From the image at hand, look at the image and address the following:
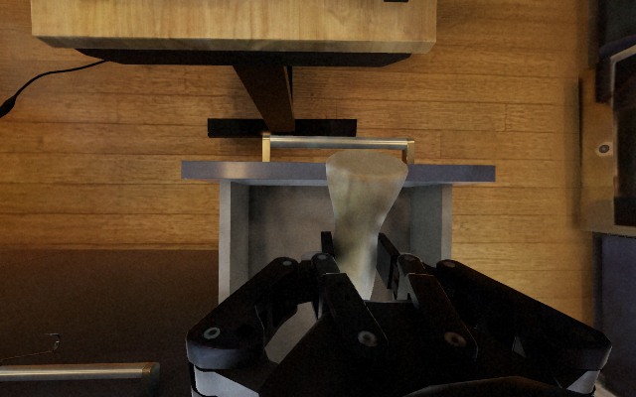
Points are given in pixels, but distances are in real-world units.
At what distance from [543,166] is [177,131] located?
1764 millimetres

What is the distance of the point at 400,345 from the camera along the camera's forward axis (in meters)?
0.07

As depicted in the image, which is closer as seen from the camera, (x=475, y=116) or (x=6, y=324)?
(x=6, y=324)

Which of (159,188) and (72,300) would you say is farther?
(159,188)

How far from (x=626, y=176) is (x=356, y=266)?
4.705ft

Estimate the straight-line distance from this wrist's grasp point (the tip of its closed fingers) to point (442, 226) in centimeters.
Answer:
15.7

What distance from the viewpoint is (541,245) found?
115.8cm

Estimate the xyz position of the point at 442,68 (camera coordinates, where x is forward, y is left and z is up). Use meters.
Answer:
(1.130, -0.602, 0.626)

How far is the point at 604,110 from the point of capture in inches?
38.94

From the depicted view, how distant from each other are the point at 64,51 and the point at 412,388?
168.2cm

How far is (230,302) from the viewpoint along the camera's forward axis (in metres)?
0.09

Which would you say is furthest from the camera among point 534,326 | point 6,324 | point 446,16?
point 446,16

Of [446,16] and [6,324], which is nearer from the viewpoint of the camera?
[6,324]

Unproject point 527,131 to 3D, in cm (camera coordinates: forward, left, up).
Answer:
(115.1, -102.8, 33.0)

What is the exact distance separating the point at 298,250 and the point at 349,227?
223 millimetres

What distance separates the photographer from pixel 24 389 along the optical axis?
0.869 ft

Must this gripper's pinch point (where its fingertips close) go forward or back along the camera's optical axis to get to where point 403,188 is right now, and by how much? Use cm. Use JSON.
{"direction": "forward", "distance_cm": 18.2}

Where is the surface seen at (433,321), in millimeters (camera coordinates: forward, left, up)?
(74, -37, -39)

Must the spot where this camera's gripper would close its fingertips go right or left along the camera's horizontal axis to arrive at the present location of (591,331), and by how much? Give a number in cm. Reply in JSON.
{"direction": "right", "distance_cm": 6.7}

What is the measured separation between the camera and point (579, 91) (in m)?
1.08

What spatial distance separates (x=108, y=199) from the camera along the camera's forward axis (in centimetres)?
106.1

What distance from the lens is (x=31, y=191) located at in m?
1.05

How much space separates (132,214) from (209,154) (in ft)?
1.45

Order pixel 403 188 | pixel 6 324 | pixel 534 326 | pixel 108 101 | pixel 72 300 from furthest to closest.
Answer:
pixel 108 101
pixel 72 300
pixel 6 324
pixel 403 188
pixel 534 326

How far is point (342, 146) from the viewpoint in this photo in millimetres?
263

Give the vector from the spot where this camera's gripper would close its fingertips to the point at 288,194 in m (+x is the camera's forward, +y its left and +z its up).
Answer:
(0.174, 0.067, 0.040)

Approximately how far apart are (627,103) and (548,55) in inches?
16.46
